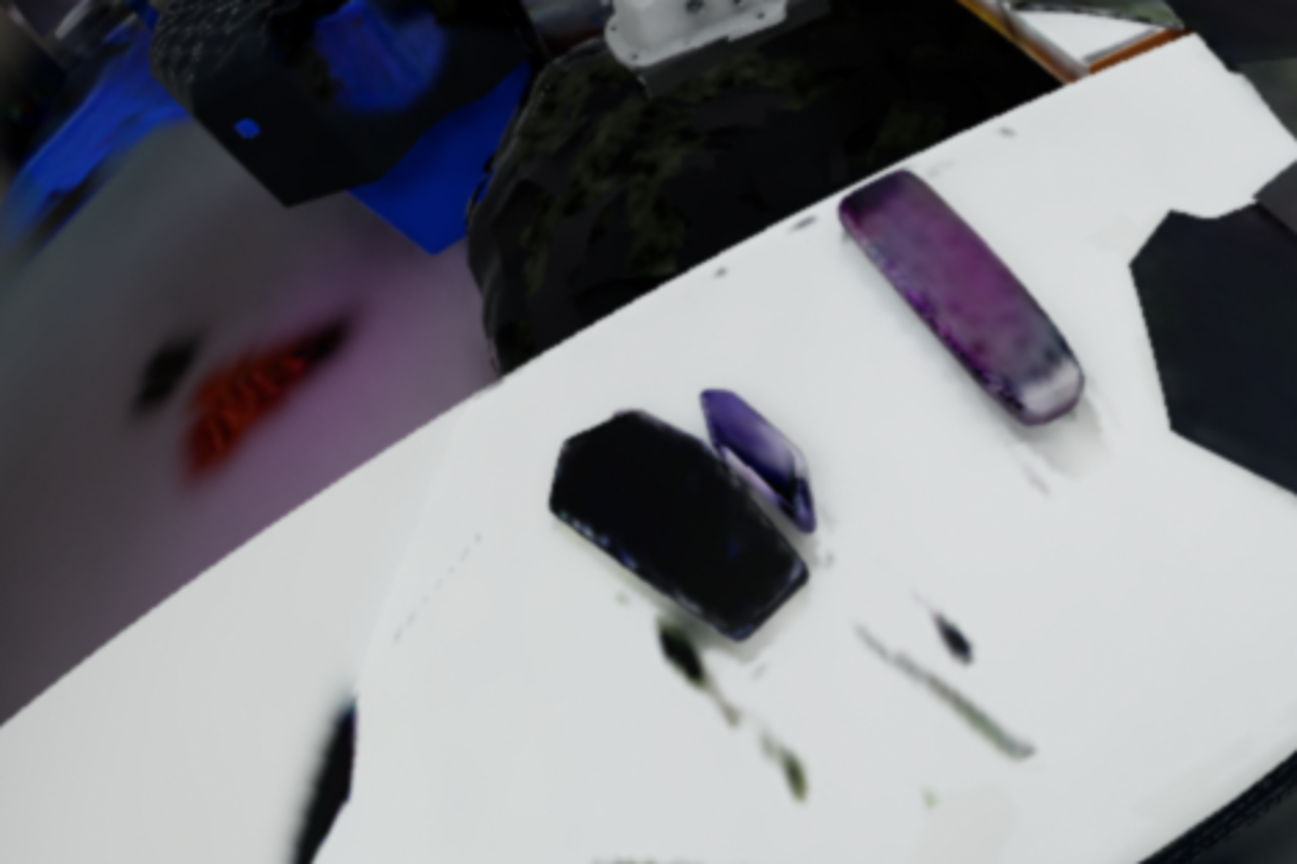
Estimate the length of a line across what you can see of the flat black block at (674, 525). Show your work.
True size ≈ 9.0 cm
Edge pixels: (637, 576), (720, 463)
Size in the image = √((720 - 637)² + (576 - 463)²) = 140 px
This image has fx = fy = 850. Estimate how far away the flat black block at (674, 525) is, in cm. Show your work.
Distance from the camera = focal length × true size / size in the image = 850 × 9.0 / 140 = 54.6 cm
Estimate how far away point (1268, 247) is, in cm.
49.2
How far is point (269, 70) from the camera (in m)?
1.333
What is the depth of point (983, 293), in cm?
51.7
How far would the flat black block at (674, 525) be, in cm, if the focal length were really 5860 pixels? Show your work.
Distance from the camera = focal length × true size / size in the image = 5860 × 9.0 / 140 = 376.7 cm
